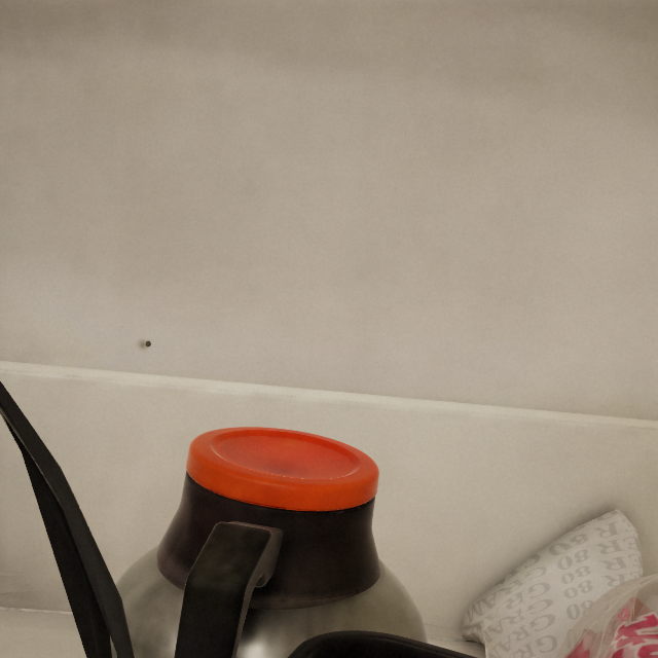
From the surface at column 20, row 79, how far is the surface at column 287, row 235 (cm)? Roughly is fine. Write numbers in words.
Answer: eighteen centimetres
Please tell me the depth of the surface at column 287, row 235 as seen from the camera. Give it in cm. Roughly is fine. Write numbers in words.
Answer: one hundred centimetres
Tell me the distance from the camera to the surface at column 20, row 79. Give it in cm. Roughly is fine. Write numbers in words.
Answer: ninety-six centimetres
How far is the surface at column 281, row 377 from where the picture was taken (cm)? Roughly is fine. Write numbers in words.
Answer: one hundred two centimetres
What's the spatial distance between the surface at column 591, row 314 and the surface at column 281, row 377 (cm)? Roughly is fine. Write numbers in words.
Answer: nineteen centimetres
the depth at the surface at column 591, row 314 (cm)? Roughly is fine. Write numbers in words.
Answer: one hundred four centimetres
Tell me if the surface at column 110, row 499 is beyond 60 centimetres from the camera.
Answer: yes
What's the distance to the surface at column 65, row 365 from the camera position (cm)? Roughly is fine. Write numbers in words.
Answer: one hundred one centimetres
